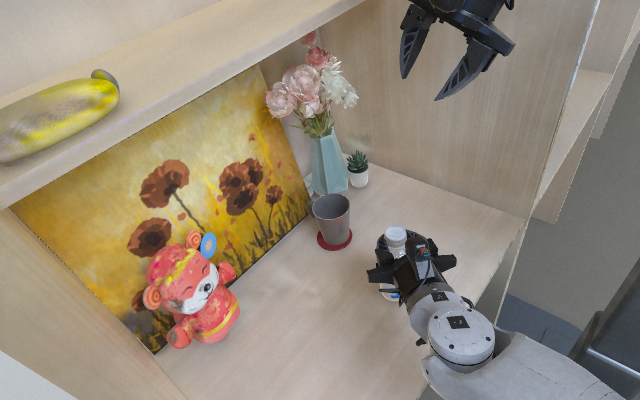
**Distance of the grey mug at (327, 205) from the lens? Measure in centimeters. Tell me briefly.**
It's about 91.4 cm away.

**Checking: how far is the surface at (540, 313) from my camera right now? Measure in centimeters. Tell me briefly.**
The depth is 142.8 cm.

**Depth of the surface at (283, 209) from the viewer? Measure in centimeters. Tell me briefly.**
It's about 93.9 cm away.

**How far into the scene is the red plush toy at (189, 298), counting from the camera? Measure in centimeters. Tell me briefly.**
67.8 cm or so.

